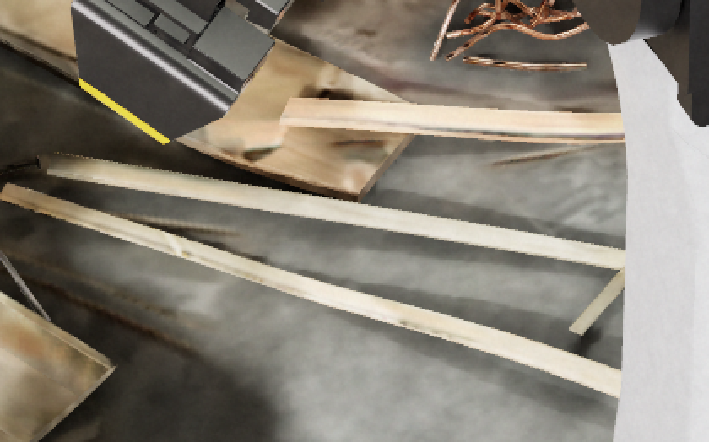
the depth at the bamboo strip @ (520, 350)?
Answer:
The bamboo strip @ (520, 350) sits about 1.29 m away.
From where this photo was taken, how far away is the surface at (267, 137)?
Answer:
That's 1.34 m.
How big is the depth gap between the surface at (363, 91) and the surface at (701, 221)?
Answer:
My estimate is 0.41 m.
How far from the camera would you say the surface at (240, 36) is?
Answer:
About 1.27 m.
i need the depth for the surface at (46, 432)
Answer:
Its depth is about 1.27 m.
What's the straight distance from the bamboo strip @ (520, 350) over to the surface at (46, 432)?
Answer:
Best guess: 0.15 m.
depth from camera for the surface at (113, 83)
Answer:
The surface at (113, 83) sits about 1.28 m away.
